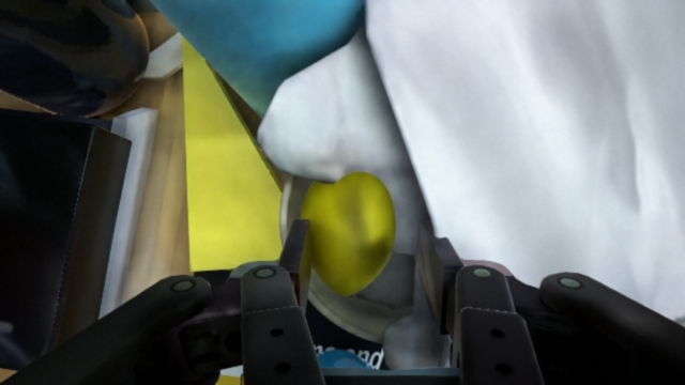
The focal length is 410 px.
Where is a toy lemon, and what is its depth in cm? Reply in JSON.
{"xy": [359, 233], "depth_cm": 13.8}
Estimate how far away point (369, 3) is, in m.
0.14
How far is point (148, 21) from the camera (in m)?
0.28
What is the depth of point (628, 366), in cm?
8.6
